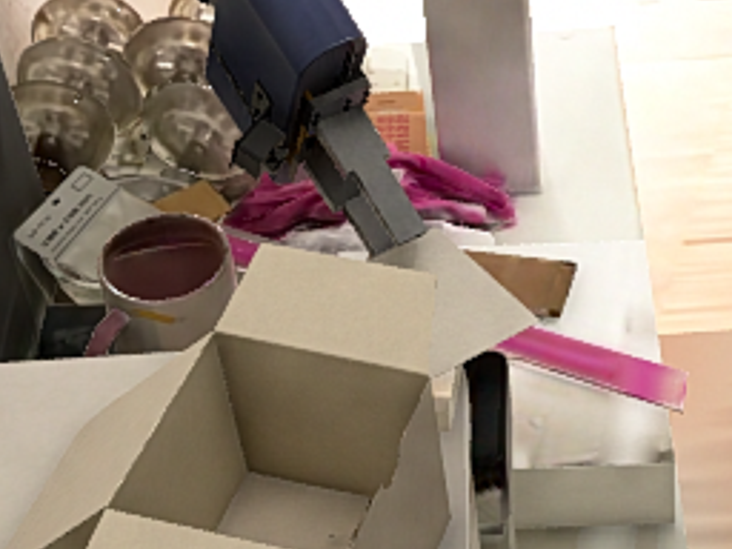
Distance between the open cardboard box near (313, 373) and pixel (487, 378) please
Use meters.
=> 0.153 m.
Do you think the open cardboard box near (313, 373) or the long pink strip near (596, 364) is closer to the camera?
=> The open cardboard box.
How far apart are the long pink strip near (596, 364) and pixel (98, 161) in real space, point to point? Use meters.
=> 0.445 m.
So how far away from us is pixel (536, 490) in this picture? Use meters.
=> 1.045 m.
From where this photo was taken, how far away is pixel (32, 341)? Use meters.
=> 1.215 m.
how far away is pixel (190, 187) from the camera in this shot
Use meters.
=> 1.260 m.
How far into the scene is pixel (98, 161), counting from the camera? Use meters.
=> 1.328 m.
